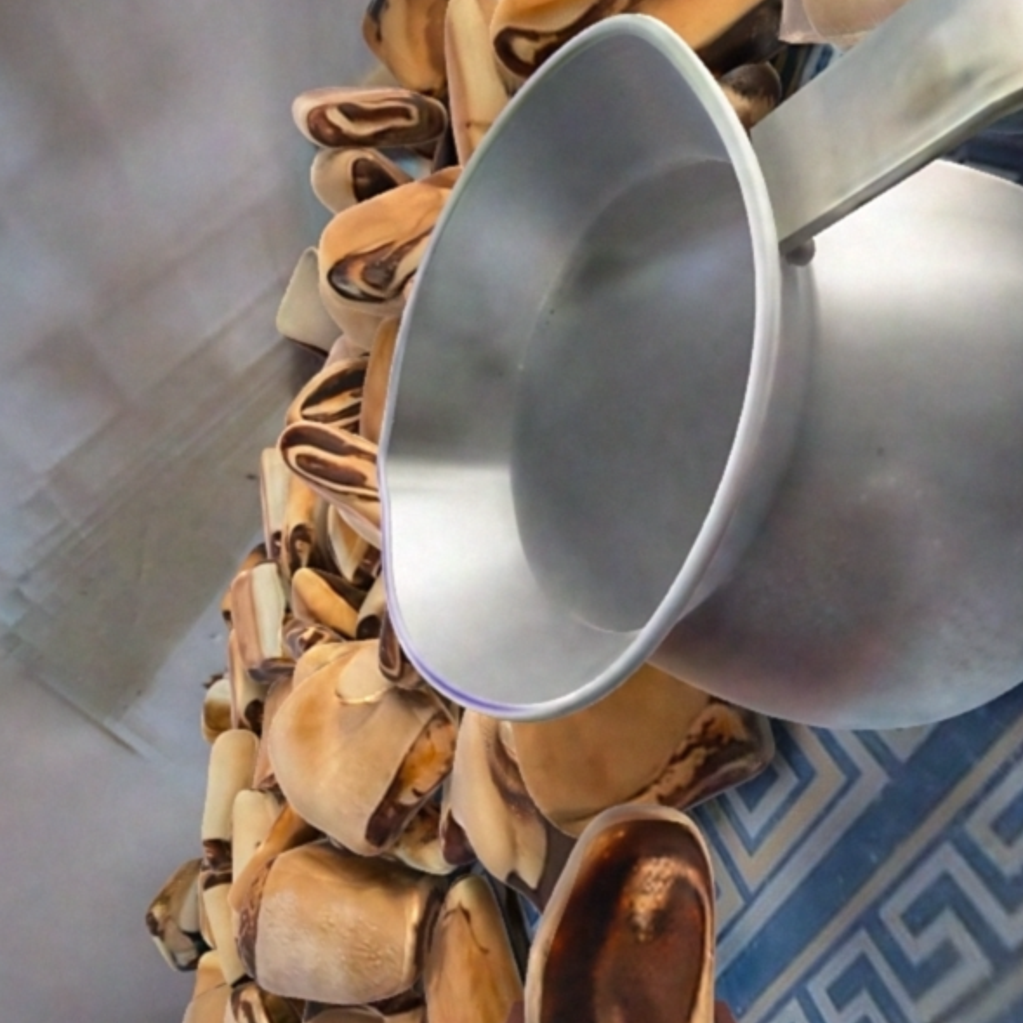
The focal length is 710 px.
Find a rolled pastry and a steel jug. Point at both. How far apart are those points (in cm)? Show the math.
Rolled pastry: pixel (388, 129), depth ≈ 50.6 cm
Steel jug: pixel (844, 409), depth ≈ 13.5 cm
Difference across the image ≈ 33.6 cm
Depth difference = 50.6 - 13.5 = 37.1 cm
Distance = √(difference across the image² + depth difference²) = √(33.6² + 37.1²) = 50.1 cm
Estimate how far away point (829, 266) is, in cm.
13.8
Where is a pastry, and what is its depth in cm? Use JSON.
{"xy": [619, 956], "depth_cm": 15.2}
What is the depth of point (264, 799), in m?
0.603
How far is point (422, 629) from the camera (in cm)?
18.2
